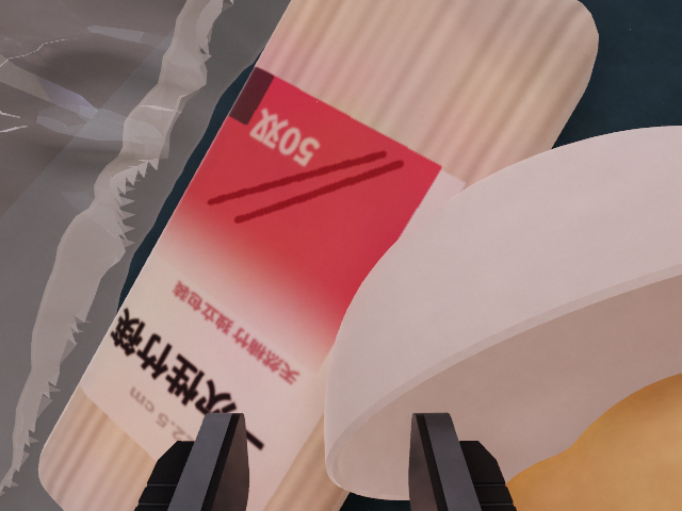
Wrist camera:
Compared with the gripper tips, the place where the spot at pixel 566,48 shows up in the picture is higher.
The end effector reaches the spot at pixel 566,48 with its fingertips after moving 6.2 centimetres right, 7.5 centimetres up and 7.2 centimetres forward.
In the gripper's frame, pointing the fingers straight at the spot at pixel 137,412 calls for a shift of 6.4 centimetres left and 3.7 centimetres down.
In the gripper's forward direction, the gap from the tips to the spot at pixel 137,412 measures 6.5 centimetres.
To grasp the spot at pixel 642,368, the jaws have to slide right.
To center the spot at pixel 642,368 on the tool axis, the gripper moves 9.3 centimetres right and 1.4 centimetres down.
